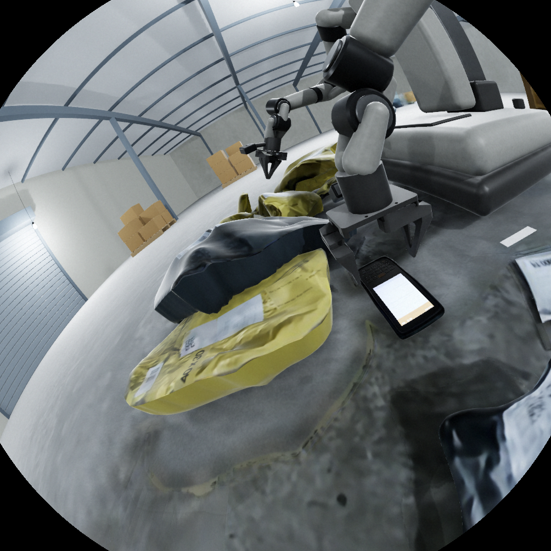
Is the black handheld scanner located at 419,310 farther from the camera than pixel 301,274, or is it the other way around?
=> pixel 301,274
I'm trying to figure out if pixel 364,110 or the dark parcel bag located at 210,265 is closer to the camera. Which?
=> pixel 364,110
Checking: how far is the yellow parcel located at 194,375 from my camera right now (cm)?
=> 21.8 cm
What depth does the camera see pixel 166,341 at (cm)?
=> 39.2 cm
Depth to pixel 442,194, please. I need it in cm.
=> 33.1 cm
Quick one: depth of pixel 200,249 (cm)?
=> 35.2 cm
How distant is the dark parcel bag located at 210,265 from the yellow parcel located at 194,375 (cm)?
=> 16.3 cm
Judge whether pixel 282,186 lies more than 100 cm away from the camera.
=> no
